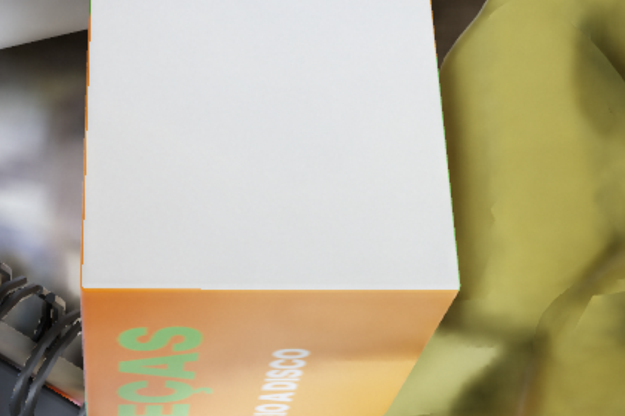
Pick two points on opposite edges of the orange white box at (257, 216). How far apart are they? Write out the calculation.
True size: about 4.2 cm
Opposite edges: (81, 216), (452, 216)
Size in the image = 452 - 81 = 371 px
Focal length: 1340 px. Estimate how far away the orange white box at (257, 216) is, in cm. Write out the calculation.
Distance from the camera = focal length * true size / size in the image = 1340 * 4.2 / 371 = 15.2 cm
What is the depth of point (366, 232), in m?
0.153
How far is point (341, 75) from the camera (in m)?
0.163
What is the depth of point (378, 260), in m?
0.152
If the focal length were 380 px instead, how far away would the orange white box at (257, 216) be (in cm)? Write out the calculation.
Distance from the camera = focal length * true size / size in the image = 380 * 4.2 / 371 = 4.3 cm
